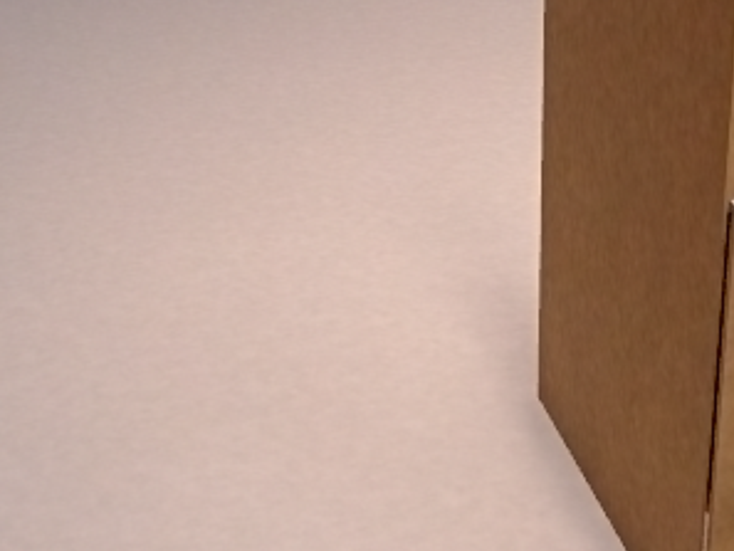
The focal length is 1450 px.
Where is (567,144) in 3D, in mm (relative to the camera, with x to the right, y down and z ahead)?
(250, -164, 1793)

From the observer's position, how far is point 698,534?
57.54 inches

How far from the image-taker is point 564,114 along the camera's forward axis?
1.79m

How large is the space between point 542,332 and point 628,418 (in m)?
0.37

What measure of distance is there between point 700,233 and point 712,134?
0.10 m

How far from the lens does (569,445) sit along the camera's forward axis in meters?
1.92

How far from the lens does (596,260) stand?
5.632 feet

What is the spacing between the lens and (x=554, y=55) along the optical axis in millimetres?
1808

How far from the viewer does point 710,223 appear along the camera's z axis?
1345 millimetres

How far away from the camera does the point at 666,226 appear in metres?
1.47

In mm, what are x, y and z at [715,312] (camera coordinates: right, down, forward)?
(331, 35, 1354)

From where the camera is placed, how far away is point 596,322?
5.713 feet

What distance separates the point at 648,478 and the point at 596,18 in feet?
1.71

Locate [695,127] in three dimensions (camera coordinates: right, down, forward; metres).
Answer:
(0.313, -0.141, 1.358)

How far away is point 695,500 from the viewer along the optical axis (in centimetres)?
145.9
